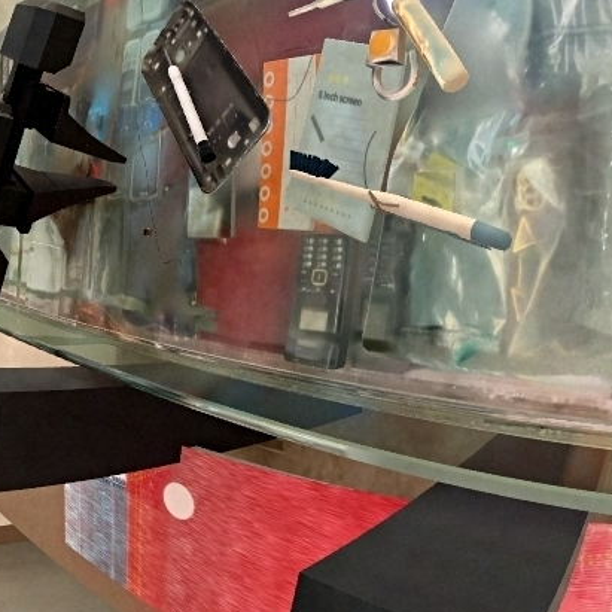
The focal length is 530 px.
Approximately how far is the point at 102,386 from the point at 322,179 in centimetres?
54.2

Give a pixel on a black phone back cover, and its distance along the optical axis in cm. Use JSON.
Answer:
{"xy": [233, 127], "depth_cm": 32.5}

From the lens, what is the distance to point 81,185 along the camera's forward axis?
310mm

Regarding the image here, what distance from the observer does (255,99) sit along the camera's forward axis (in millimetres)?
313

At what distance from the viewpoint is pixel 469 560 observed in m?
0.315

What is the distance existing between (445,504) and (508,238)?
0.877ft

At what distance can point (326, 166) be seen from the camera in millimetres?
276

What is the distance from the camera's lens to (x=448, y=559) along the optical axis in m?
0.318

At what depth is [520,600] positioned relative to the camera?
26.3cm

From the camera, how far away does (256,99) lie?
0.312 m

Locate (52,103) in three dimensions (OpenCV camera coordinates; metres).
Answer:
(-0.143, -0.116, 0.264)

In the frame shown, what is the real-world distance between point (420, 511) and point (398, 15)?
0.340 metres

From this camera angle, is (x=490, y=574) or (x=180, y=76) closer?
(x=490, y=574)

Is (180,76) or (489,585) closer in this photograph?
(489,585)

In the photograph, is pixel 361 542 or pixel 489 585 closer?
pixel 489 585

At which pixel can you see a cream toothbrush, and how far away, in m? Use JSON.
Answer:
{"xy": [469, 228], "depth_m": 0.226}

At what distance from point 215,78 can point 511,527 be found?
387 millimetres

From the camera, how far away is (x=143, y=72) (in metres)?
0.377

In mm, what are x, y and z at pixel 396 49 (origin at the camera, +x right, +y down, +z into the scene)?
(52, -124, 246)
